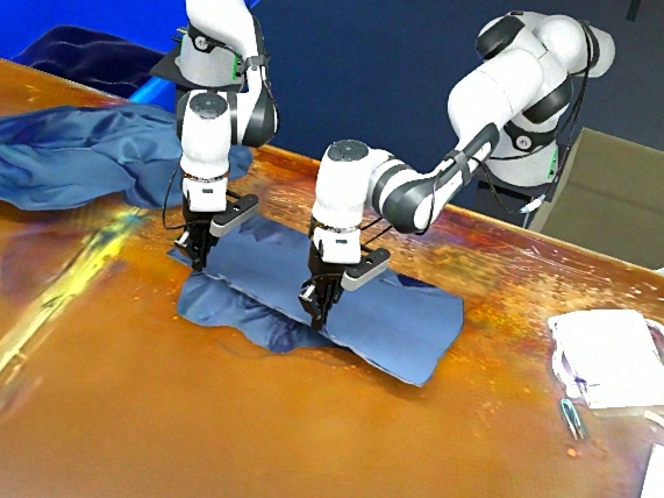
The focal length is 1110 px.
depth margin the spot at pixel (106, 19) over the crumpled blue garment at (34, 146) (feet) = 4
the spot at pixel (547, 80) distance from viewpoint (feet) = 7
camera-to-spot at pixel (287, 300) distance (feet) = 7
sensor-to-spot at pixel (1, 31) distance (feet) = 11
the spot at pixel (464, 120) depth from viewpoint (feet) = 6
the spot at pixel (611, 347) camera depth (feet) = 7
distance from the spot at pixel (287, 300) to the crumpled blue garment at (34, 146) (feet) = 2
